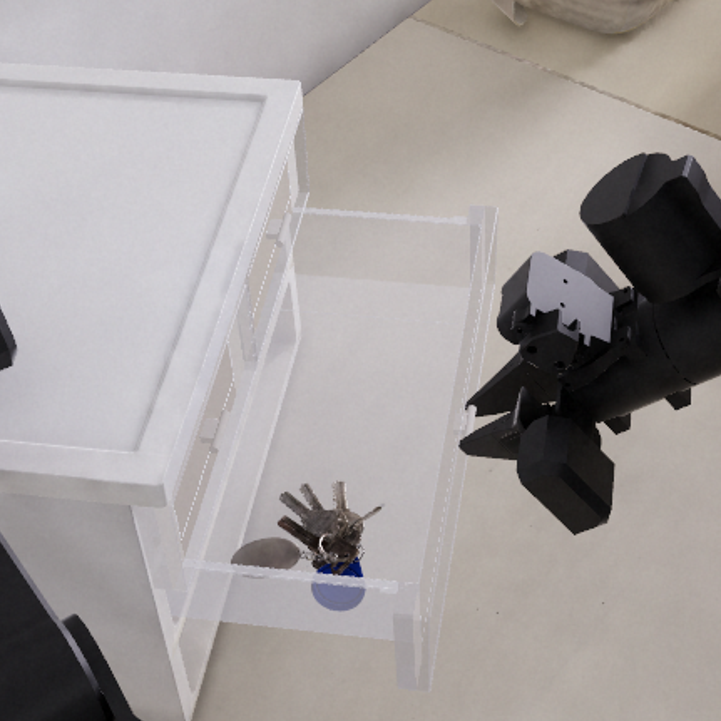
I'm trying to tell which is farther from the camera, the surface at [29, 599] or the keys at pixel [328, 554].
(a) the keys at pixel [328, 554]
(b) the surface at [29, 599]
a
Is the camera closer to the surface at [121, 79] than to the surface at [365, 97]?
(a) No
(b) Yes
b
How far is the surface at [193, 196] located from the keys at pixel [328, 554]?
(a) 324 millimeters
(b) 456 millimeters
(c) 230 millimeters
c
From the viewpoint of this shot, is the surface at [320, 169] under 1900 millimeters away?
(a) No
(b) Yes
b
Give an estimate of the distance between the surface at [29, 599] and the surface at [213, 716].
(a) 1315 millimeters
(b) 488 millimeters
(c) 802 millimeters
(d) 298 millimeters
b
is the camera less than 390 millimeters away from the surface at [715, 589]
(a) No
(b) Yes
a
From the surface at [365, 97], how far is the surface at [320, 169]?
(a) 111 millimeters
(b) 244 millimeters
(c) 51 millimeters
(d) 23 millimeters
a
